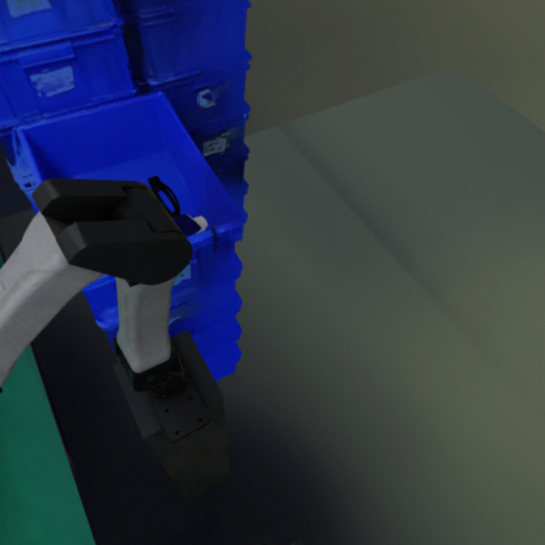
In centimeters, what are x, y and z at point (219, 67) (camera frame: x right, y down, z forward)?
(-14.2, -54.5, 117.3)

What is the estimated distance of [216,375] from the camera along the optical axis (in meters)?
1.46

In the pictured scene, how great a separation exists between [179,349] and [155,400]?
0.10 metres

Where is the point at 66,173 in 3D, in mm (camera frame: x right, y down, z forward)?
(-527, -251, 1121)

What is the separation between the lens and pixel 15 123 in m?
1.00

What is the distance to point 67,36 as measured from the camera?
92.5 centimetres

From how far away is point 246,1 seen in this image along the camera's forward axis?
1.09 metres

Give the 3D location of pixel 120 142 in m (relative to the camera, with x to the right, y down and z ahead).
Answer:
(-0.392, -0.334, 1.133)

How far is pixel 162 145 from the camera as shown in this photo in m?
1.20

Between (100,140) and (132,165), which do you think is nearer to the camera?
(100,140)

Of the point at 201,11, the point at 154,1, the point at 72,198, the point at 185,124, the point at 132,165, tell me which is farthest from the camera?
the point at 185,124

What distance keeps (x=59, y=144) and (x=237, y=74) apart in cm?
51.3

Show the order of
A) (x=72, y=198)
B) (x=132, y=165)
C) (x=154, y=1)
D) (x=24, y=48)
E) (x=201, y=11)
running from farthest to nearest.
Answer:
(x=132, y=165) → (x=201, y=11) → (x=154, y=1) → (x=24, y=48) → (x=72, y=198)

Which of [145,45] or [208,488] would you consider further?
[208,488]

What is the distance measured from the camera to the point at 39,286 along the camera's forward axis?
37.9cm

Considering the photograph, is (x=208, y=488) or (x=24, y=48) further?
(x=208, y=488)

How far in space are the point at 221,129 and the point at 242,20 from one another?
32.2 cm

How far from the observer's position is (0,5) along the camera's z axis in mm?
839

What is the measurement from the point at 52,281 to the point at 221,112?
1048 millimetres

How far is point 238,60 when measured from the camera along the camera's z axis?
3.912ft

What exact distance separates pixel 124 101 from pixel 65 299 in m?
0.80

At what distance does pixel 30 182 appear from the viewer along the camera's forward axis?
113.2cm

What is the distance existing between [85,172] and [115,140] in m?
0.12
